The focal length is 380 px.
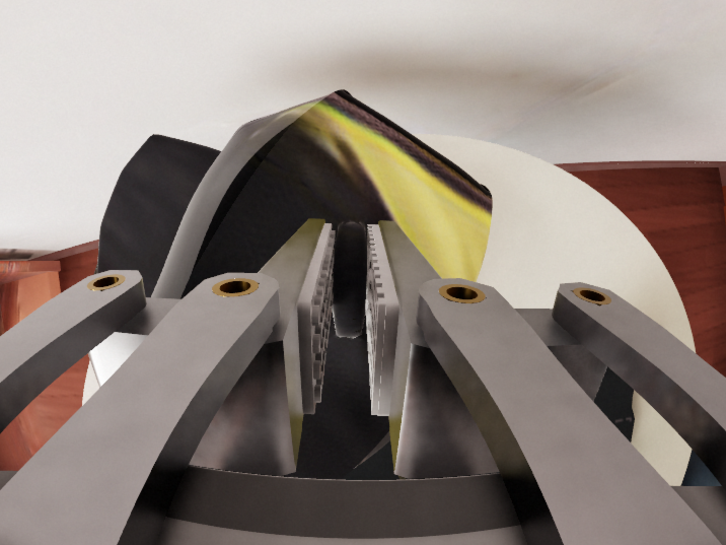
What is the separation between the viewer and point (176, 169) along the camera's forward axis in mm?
250

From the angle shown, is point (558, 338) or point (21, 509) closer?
point (21, 509)

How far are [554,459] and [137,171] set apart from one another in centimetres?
31.1

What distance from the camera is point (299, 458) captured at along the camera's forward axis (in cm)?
13.6

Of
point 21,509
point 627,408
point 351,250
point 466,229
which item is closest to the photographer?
point 21,509

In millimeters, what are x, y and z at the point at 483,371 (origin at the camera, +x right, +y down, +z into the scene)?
(10, 8, 30)

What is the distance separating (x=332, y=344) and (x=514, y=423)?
98 millimetres

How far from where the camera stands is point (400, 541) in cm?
2.0

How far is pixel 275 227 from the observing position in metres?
0.116

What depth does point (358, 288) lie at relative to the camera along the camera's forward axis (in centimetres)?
10.0

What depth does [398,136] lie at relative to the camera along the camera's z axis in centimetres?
14.9

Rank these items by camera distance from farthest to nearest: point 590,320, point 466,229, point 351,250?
1. point 466,229
2. point 351,250
3. point 590,320

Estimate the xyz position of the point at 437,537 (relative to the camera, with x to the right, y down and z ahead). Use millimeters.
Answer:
(5, 17, 20)

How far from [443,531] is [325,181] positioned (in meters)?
0.112

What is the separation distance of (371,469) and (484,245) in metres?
0.267

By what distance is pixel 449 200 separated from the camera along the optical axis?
5.98 inches

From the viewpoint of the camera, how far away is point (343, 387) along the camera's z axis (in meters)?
0.131

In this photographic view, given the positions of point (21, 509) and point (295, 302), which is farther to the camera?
point (295, 302)

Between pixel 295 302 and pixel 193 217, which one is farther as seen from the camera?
pixel 193 217

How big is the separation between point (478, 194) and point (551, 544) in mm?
162

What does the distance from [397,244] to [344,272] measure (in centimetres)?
2.1

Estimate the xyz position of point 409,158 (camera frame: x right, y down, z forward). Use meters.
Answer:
(0.018, -0.046, 0.147)

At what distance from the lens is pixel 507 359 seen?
0.105 ft
